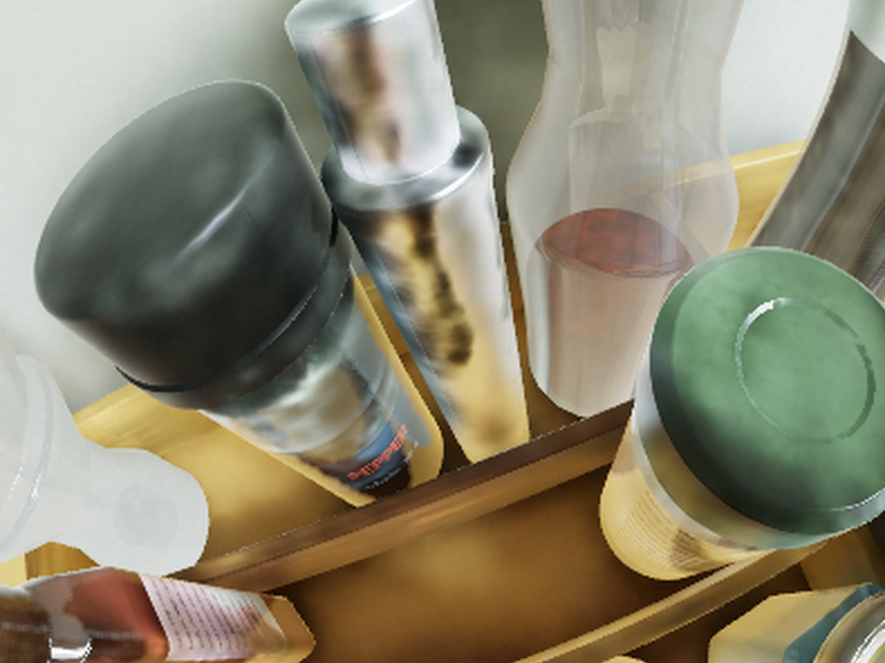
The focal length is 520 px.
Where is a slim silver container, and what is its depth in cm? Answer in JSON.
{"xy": [393, 75], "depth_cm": 4.9}
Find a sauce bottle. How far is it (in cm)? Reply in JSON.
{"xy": [193, 641], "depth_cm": 9.2}
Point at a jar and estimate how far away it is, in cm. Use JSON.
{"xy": [184, 243], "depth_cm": 5.2}
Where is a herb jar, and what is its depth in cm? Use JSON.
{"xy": [796, 440], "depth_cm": 6.2}
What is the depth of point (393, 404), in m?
0.122
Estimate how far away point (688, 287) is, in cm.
7.4
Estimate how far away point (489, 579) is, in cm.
16.0
